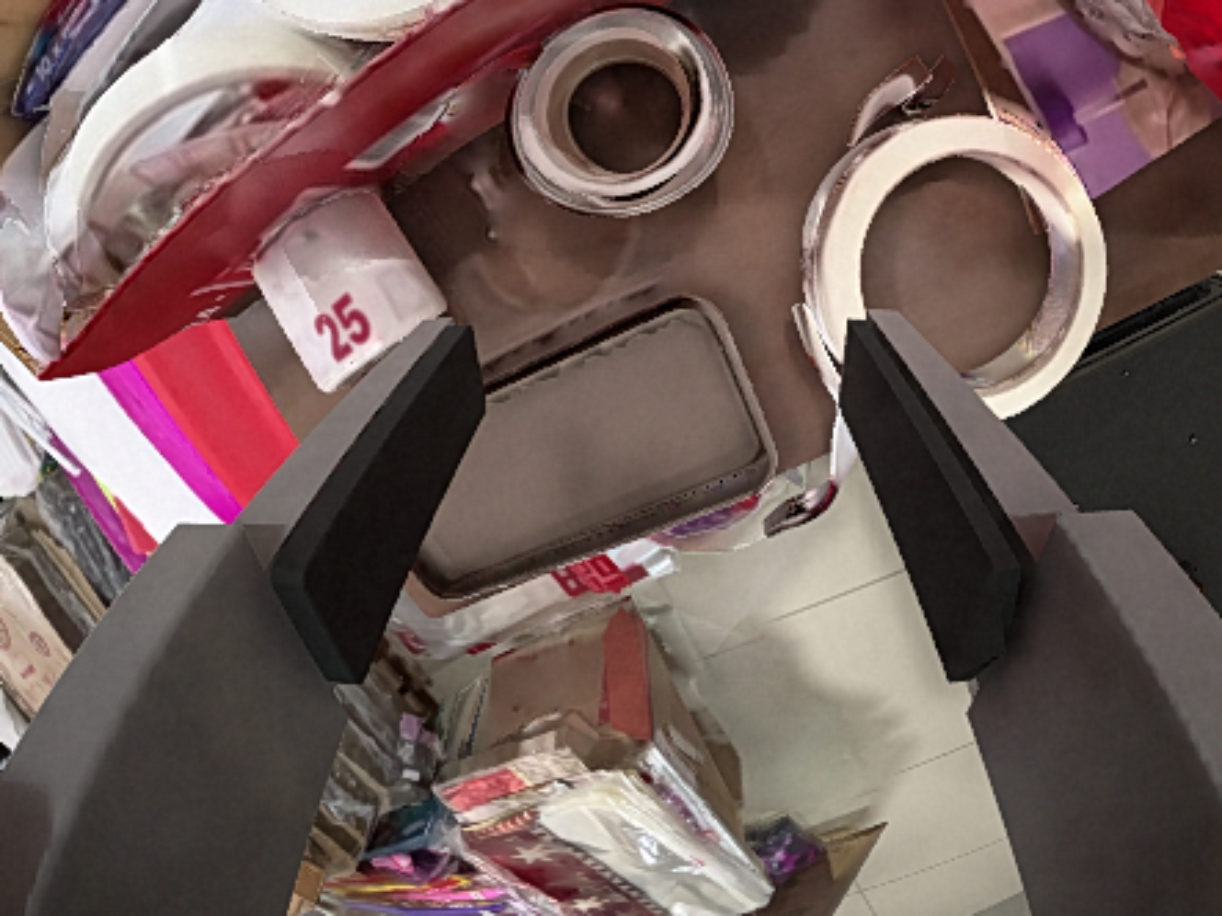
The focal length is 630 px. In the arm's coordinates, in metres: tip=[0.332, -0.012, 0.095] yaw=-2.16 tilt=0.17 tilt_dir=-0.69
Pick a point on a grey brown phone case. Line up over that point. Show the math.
Grey brown phone case: pixel (558, 448)
Going straight down, the gripper lands at: (665, 258)
Error right in the picture ≈ -0.039 m
Error up in the picture ≈ -0.064 m
Picture right, in the arm's axes = (cos(yaw), sin(yaw)) = (cos(-2.16), sin(-2.16)) = (-0.556, -0.831)
Picture up, in the arm's axes = (-sin(yaw), cos(yaw)) = (0.831, -0.556)
Move = error right × picture right + error up × picture up = -0.039 × (-0.556, -0.831) + (-0.064) × (0.831, -0.556) = (-0.031, 0.068) m
Target = tip + move = (0.332, -0.012) + (-0.031, 0.068) = (0.301, 0.056) m
Length of the move = √((-0.031)² + 0.068²) = 0.075 m
Lined up to begin with (within 0.02 m)? 0.075 ≥ 0.02, so no
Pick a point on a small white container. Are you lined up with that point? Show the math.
Small white container: pixel (335, 244)
Going straight down, the gripper lands at: (665, 258)
Error right in the picture ≈ -0.092 m
Error up in the picture ≈ 0.014 m
Picture right, in the arm's axes = (cos(yaw), sin(yaw)) = (cos(-2.16), sin(-2.16)) = (-0.556, -0.831)
Picture up, in the arm's axes = (-sin(yaw), cos(yaw)) = (0.831, -0.556)
Move = error right × picture right + error up × picture up = -0.092 × (-0.556, -0.831) + 0.014 × (0.831, -0.556) = (0.063, 0.069) m
Target = tip + move = (0.332, -0.012) + (0.063, 0.069) = (0.395, 0.057) m
Length of the move = √(0.063² + 0.069²) = 0.093 m
Lined up (within 0.02 m)? 0.093 ≥ 0.02, so no
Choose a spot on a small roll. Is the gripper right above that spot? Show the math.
Small roll: pixel (649, 28)
Going straight down, the gripper lands at: (665, 258)
Error right in the picture ≈ -0.003 m
Error up in the picture ≈ 0.062 m
Picture right, in the arm's axes = (cos(yaw), sin(yaw)) = (cos(-2.16), sin(-2.16)) = (-0.556, -0.831)
Picture up, in the arm's axes = (-sin(yaw), cos(yaw)) = (0.831, -0.556)
Move = error right × picture right + error up × picture up = -0.003 × (-0.556, -0.831) + 0.062 × (0.831, -0.556) = (0.053, -0.032) m
Target = tip + move = (0.332, -0.012) + (0.053, -0.032) = (0.385, -0.044) m
Length of the move = √(0.053² + (-0.032)²) = 0.062 m
Lined up (within 0.02 m)? 0.062 ≥ 0.02, so no
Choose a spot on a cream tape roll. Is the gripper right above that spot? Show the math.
Cream tape roll: pixel (1030, 379)
Going straight down, the gripper lands at: (665, 258)
Error right in the picture ≈ 0.120 m
Error up in the picture ≈ -0.033 m
Picture right, in the arm's axes = (cos(yaw), sin(yaw)) = (cos(-2.16), sin(-2.16)) = (-0.556, -0.831)
Picture up, in the arm's axes = (-sin(yaw), cos(yaw)) = (0.831, -0.556)
Move = error right × picture right + error up × picture up = 0.120 × (-0.556, -0.831) + (-0.033) × (0.831, -0.556) = (-0.094, -0.081) m
Target = tip + move = (0.332, -0.012) + (-0.094, -0.081) = (0.238, -0.093) m
Length of the move = √((-0.094)² + (-0.081)²) = 0.124 m
Lined up (within 0.02 m)? 0.124 ≥ 0.02, so no
